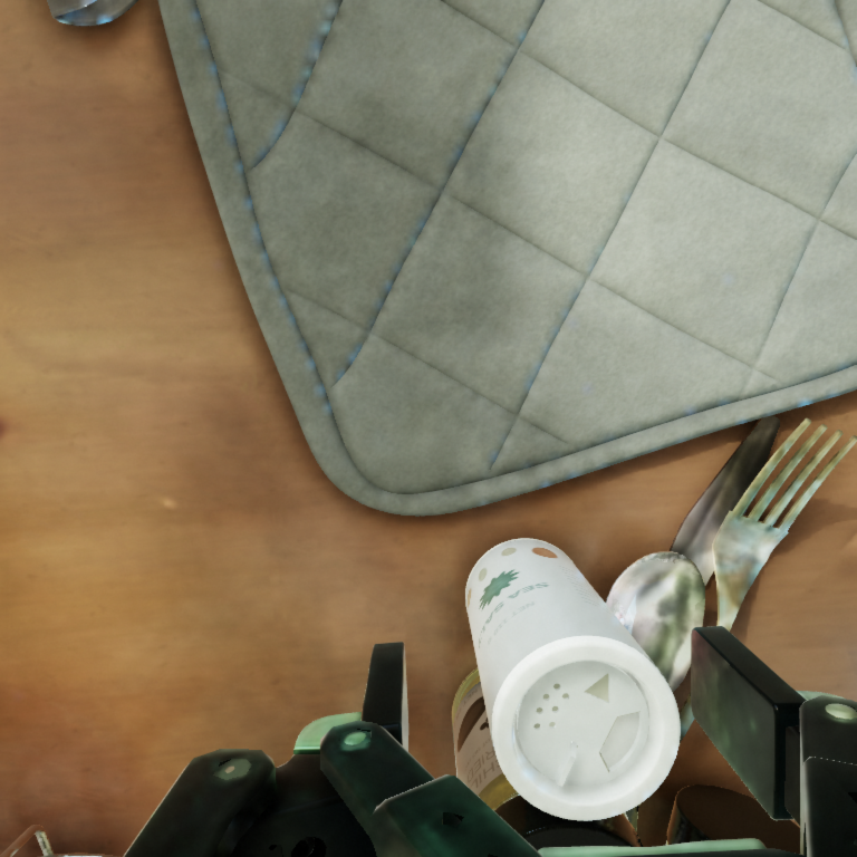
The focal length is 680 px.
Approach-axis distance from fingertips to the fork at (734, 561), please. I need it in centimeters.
6.9 cm
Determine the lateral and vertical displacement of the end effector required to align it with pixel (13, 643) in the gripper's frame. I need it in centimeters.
Left by 17.1 cm, down by 2.4 cm
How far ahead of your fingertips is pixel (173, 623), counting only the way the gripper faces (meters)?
0.074 m
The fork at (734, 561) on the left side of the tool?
No
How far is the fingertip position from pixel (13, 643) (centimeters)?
18.8 cm
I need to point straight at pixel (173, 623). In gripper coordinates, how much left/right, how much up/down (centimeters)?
Left by 11.5 cm, down by 1.7 cm
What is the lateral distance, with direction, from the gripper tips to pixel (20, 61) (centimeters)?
Left by 15.8 cm
